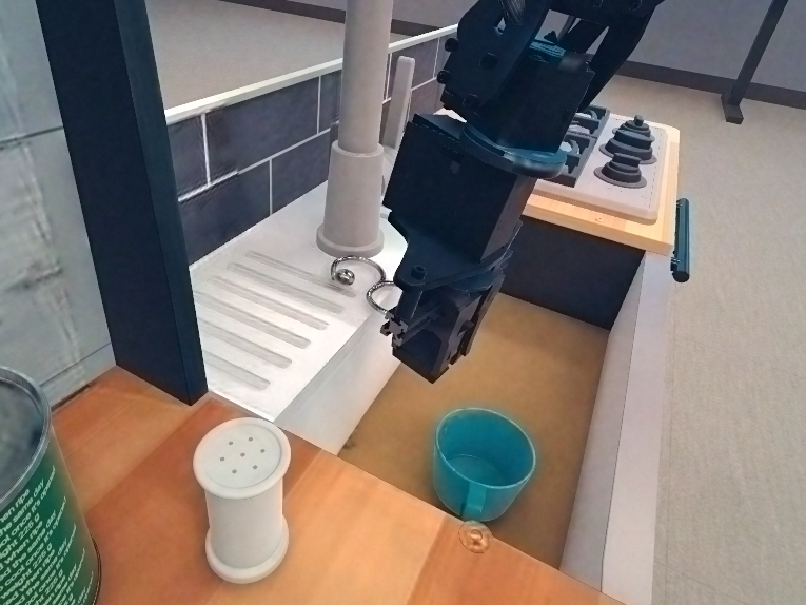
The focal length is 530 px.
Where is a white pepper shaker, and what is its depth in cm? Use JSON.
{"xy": [244, 445], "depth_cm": 17.2}
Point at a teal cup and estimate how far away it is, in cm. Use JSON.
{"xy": [503, 465], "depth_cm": 34.3}
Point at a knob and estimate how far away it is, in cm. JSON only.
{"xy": [629, 142], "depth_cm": 55.7}
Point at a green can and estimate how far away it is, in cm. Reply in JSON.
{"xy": [36, 586], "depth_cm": 14.1}
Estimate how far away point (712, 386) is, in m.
1.078
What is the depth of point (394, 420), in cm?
37.9
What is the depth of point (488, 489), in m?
0.293
